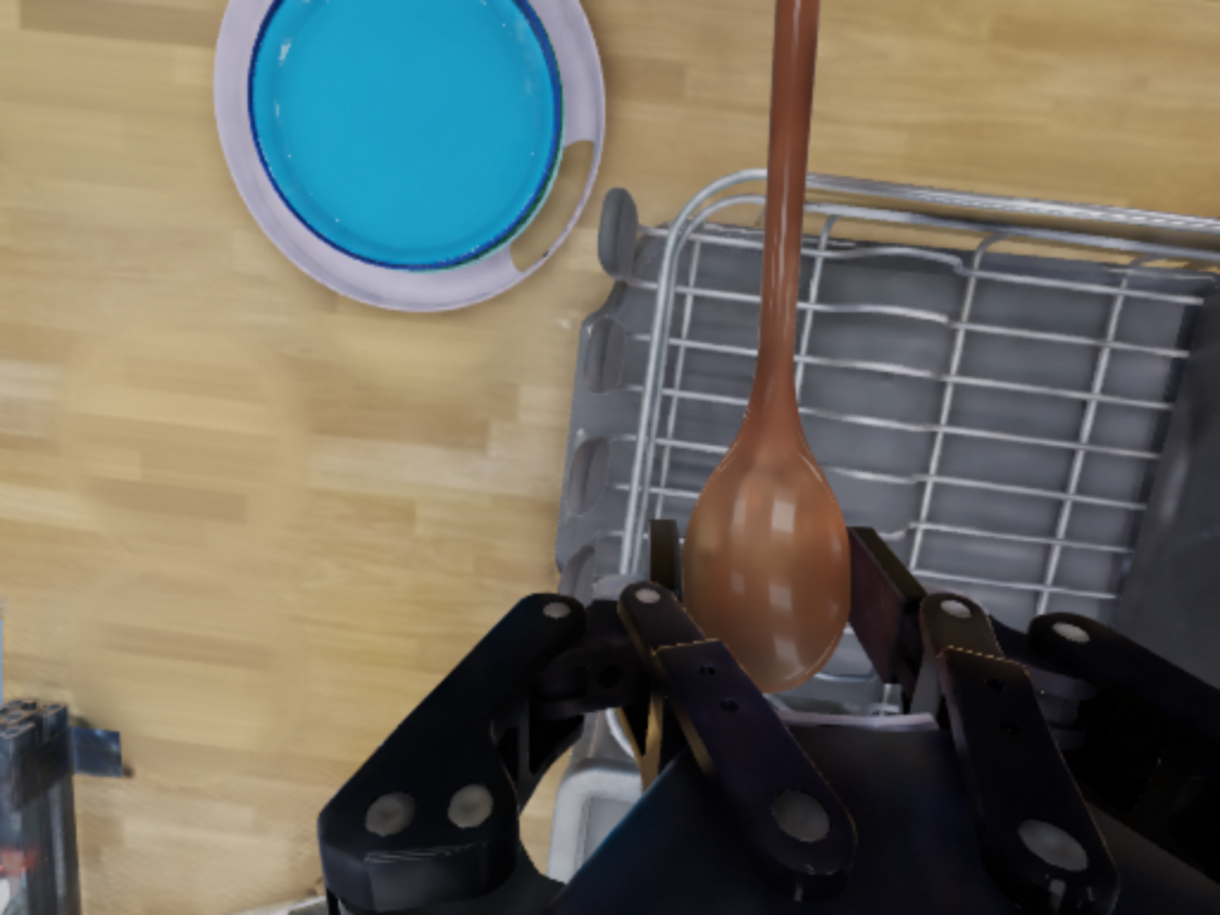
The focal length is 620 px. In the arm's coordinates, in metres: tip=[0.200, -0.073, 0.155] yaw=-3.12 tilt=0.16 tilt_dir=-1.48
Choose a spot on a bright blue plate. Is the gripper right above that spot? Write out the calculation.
Bright blue plate: at (437, 89)
Where the gripper would land: (692, 446)
Offset right in the picture ~ -0.162 m
Offset up in the picture ~ 0.208 m
Picture right, in the arm's axes = (cos(yaw), sin(yaw)) = (cos(-3.12), sin(-3.12)) = (-1.000, -0.022)
Picture up, in the arm's axes = (-sin(yaw), cos(yaw)) = (0.022, -1.000)
Move = offset right * picture right + offset up * picture up = -0.162 * (-1.000, -0.022) + 0.208 * (0.022, -1.000) = (0.167, -0.204) m
New position = tip + move = (0.200, -0.073) + (0.167, -0.204) = (0.367, -0.277) m
Length of the move = sqrt(0.167**2 + (-0.204)**2) = 0.264 m
Lined up (within 0.02 m)? 0.264 >= 0.02, so no
